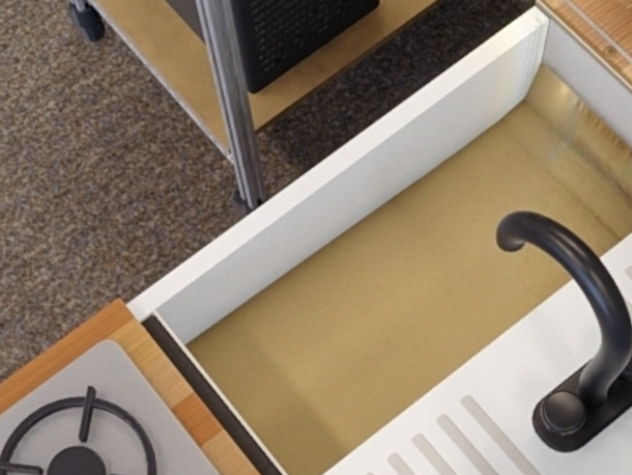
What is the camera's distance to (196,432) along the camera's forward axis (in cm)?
75.5

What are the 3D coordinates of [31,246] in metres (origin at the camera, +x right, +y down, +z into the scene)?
(-0.303, 0.009, 1.397)

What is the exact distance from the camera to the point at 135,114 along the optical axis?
145.8 cm

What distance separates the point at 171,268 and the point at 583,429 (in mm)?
713

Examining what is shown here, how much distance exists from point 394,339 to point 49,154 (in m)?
0.684

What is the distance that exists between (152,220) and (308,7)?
324 millimetres

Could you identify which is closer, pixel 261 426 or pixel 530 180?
pixel 261 426

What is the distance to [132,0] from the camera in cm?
131.4

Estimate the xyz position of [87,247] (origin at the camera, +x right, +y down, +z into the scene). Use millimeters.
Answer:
(-242, 10, 1393)

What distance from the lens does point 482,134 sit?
3.092 ft

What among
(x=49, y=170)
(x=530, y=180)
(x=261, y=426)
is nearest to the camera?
(x=261, y=426)

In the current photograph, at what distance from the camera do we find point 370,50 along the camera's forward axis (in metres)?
1.280

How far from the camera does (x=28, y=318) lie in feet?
4.471

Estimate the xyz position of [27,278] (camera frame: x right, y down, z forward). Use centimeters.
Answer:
(-30.4, 4.3, 138.2)

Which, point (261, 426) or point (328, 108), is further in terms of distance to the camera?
point (328, 108)

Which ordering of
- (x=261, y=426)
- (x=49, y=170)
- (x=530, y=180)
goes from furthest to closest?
(x=49, y=170) > (x=530, y=180) > (x=261, y=426)

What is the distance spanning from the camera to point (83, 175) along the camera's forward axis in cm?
143.0

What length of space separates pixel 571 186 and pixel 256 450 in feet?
1.015

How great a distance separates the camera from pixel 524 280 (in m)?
0.894

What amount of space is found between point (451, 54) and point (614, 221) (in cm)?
59.5

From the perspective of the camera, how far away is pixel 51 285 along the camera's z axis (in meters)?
1.377

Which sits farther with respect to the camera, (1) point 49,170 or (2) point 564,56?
(1) point 49,170
